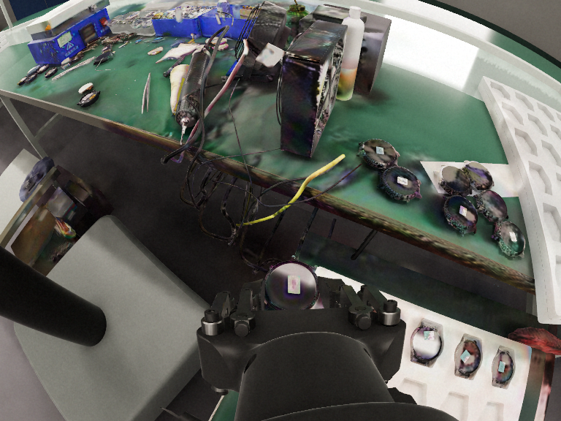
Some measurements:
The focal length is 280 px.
camera to the cooling fan located at (321, 74) distance pls
Answer in a sentence.

The cooling fan located at (321, 74) sits about 23.0 centimetres away.

Determine whether the watch located at (423, 335) is located at a distance greater than 50 centimetres from the camera.

No

What is the distance between the camera and pixel (560, 178)? Tell me briefly.

29.1 centimetres.

How much farther than pixel (250, 142) is pixel (217, 237) from the camera? Answer in a sentence.

I'd say 9.5 centimetres.

